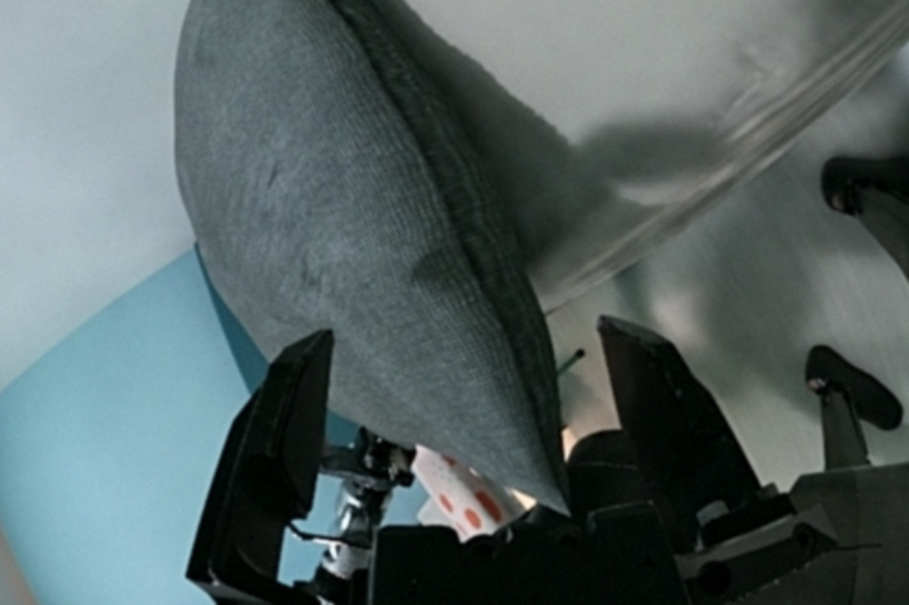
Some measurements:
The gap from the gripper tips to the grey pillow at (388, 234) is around 43 mm.
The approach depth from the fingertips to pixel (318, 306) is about 31 mm.
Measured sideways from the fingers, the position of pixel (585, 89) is 50 mm to the right.
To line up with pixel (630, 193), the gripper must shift right.
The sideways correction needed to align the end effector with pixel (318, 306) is 55 mm to the left.
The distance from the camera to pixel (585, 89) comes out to 138 mm.
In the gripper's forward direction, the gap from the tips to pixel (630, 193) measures 56 mm.
